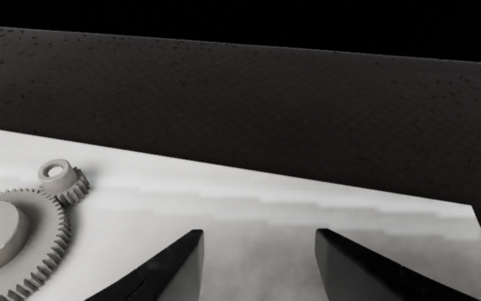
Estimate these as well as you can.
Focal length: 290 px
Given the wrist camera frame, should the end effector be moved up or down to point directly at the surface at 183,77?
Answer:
Up
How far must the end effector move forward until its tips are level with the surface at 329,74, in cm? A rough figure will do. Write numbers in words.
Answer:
Eighteen centimetres
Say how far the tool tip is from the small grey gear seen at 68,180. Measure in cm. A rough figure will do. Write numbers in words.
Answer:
Eleven centimetres
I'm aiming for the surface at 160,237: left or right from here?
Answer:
Left
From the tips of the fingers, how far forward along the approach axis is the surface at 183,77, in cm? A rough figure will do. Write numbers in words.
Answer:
Eighteen centimetres
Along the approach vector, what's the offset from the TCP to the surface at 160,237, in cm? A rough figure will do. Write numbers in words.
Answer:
Four centimetres
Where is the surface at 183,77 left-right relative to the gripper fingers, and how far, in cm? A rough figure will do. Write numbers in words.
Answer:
Left six centimetres
